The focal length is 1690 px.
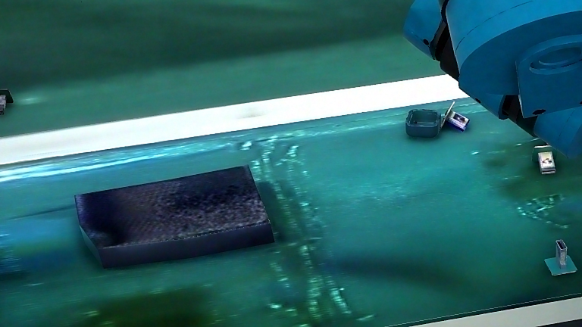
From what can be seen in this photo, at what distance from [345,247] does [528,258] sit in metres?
0.155

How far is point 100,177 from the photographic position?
1567mm

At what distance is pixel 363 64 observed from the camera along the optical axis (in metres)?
1.721

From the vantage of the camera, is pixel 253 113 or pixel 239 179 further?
pixel 253 113

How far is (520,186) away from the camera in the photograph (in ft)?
4.945

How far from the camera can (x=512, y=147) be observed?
5.125ft

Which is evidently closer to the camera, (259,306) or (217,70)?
(259,306)

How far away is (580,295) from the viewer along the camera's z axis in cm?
137.2

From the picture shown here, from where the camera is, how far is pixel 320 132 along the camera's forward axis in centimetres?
160.4

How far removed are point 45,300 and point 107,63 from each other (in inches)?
16.24

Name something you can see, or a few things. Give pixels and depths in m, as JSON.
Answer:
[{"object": "white rail", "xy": [126, 132], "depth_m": 1.625}, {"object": "black block", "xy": [170, 225], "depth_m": 1.453}, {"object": "dark square housing", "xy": [414, 126], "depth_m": 1.577}]

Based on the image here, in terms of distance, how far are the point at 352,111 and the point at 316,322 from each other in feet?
1.060

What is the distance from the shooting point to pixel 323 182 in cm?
153.4

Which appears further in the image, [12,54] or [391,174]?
[12,54]

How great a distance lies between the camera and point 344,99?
1.649 metres

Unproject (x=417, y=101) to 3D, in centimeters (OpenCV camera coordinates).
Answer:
(12.3, -6.1, 163.7)

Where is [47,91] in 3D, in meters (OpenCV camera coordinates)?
(-0.248, -0.073, 1.718)

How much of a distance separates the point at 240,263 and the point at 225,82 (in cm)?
32.2
